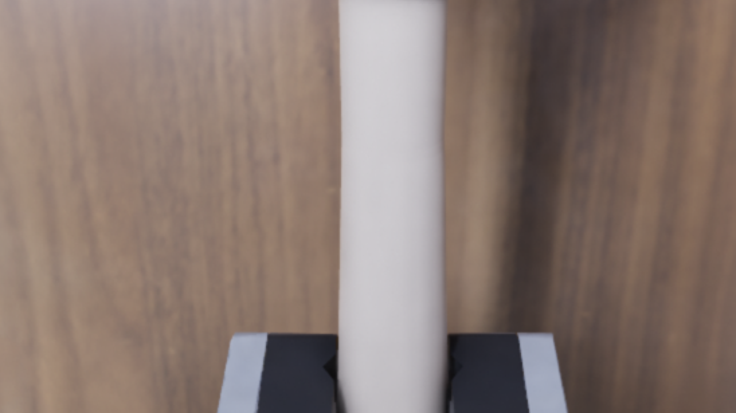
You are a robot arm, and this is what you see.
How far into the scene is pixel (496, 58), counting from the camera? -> 0.223 metres
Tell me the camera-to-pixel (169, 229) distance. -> 0.241 metres
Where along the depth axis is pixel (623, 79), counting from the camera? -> 0.224 metres
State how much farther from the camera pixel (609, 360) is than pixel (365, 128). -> 0.142 metres
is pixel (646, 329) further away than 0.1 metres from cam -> yes
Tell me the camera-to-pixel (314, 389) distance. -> 0.126 metres
